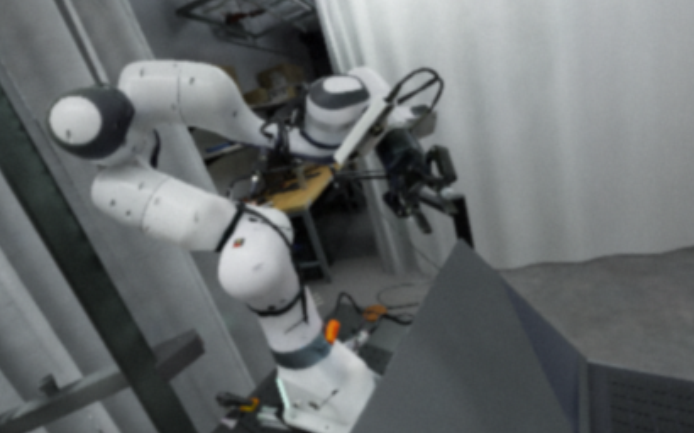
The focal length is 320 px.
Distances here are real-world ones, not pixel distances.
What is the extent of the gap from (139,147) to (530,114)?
219.1 cm

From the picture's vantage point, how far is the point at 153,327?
0.982m

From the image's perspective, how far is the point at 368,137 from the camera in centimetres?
52.5

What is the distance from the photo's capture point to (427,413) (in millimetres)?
302

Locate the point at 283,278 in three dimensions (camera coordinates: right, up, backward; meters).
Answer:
(-0.106, -0.099, -0.509)

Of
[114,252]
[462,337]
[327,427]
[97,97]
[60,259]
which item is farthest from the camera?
[114,252]

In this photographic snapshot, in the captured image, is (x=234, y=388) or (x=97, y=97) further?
(x=234, y=388)

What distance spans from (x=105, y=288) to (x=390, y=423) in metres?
0.263

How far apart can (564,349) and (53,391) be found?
0.615 meters

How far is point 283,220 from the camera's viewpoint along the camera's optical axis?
612mm

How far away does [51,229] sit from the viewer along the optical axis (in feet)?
0.732

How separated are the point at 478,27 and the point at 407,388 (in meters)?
2.127

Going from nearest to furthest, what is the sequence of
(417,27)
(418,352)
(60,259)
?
(60,259)
(418,352)
(417,27)

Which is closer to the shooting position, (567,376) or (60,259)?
(60,259)

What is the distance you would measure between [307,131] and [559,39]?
192.7 centimetres

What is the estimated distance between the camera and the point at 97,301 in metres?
0.243

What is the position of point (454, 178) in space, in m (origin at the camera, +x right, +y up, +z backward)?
(0.158, 0.059, -0.493)

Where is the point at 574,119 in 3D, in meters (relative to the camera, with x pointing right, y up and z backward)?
(1.324, 0.579, -1.973)

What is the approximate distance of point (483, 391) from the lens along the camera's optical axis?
13.85 inches

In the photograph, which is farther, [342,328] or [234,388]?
[234,388]

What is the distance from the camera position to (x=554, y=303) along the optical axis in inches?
79.49

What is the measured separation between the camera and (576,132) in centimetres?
200.0

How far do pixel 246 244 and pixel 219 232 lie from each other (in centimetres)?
12.6
